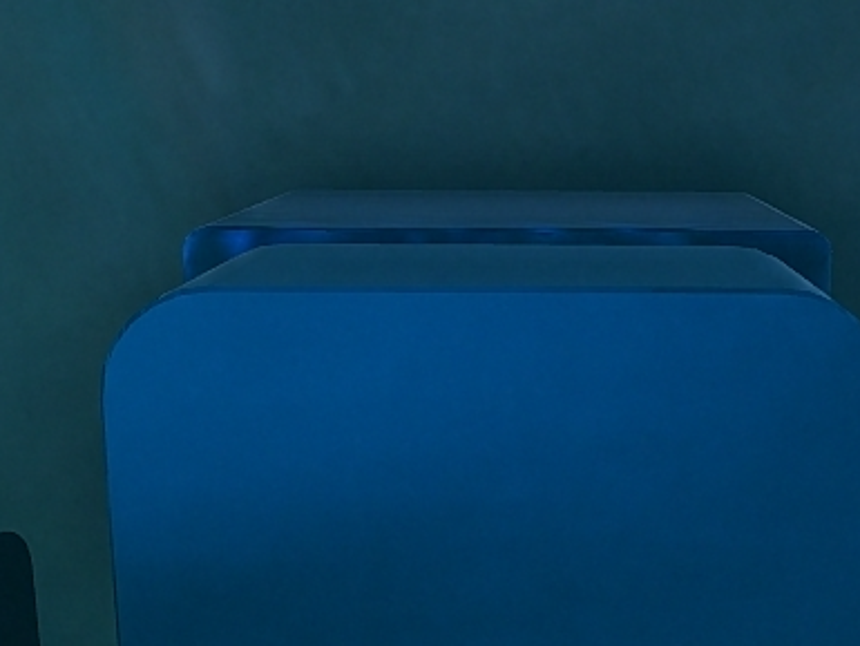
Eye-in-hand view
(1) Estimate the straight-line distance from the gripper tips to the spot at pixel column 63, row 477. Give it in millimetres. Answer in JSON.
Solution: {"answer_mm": 84}
